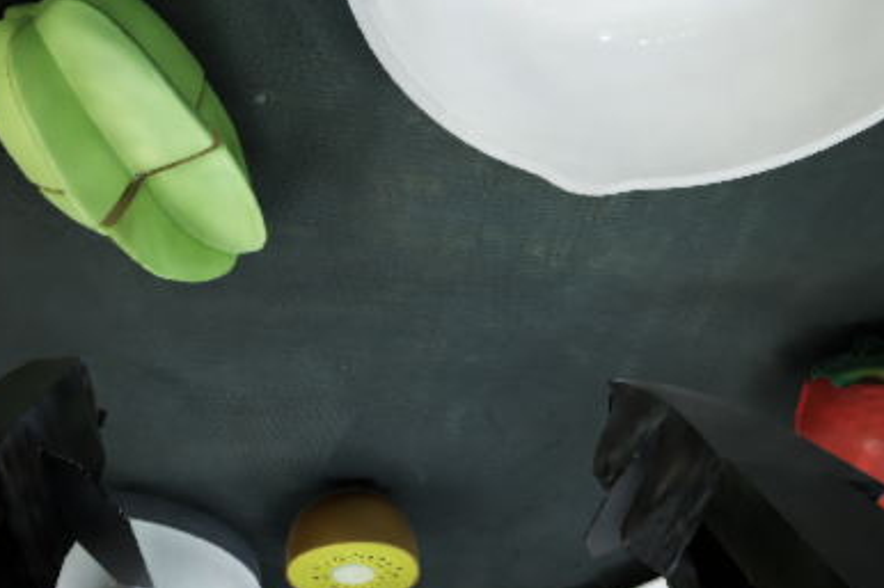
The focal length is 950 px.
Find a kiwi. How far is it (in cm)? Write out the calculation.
Position in the image: (374, 559)
Endpoints: (286, 544), (416, 544)
Size in pixels = 416 - 286 = 130 px
Physical size ≈ 4.3 cm
Depth = focal length * physical size / size in pixels = 950 * 4.3 / 130 = 31.4 cm
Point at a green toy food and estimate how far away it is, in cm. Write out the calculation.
Position in the image: (111, 113)
Endpoints: (29, 3), (148, 171)
Size in pixels = sqrt((148 - 29)^2 + (171 - 3)^2) = 206 px
Physical size ≈ 3.7 cm
Depth = focal length * physical size / size in pixels = 950 * 3.7 / 206 = 17.1 cm
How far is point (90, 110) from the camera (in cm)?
17.7
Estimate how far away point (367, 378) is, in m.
0.287
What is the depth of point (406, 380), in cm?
28.8
